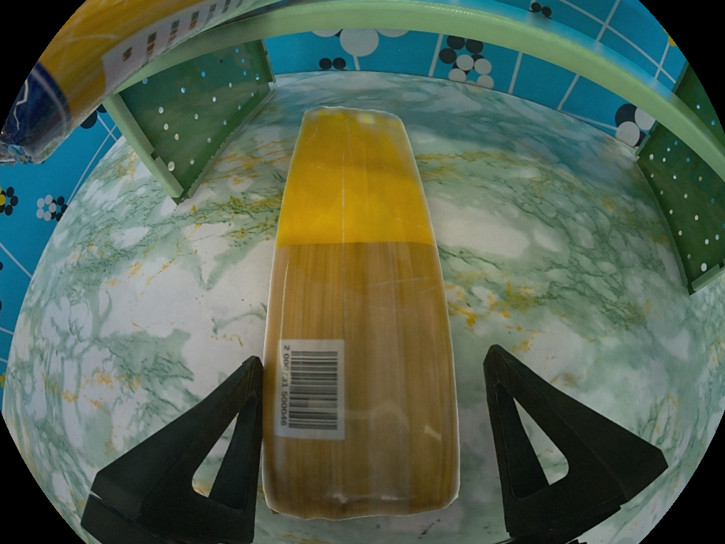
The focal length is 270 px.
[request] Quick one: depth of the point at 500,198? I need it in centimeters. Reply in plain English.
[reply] Seen from the camera, the point at 500,198 lies at a depth of 17.3 centimeters.
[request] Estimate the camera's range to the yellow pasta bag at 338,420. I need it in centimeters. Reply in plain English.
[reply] Relative to the camera, the yellow pasta bag at 338,420 sits at a depth of 8.5 centimeters.
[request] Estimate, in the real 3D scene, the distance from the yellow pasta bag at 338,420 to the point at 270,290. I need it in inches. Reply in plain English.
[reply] The vector from the yellow pasta bag at 338,420 to the point at 270,290 has a length of 2.5 inches.
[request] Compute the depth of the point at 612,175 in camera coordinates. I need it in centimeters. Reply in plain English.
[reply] In this image, the depth of the point at 612,175 is roughly 19.0 centimeters.
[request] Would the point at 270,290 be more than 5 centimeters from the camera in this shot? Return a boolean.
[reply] True
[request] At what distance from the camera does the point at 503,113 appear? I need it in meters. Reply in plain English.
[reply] The camera sees the point at 503,113 at a depth of 0.230 meters.
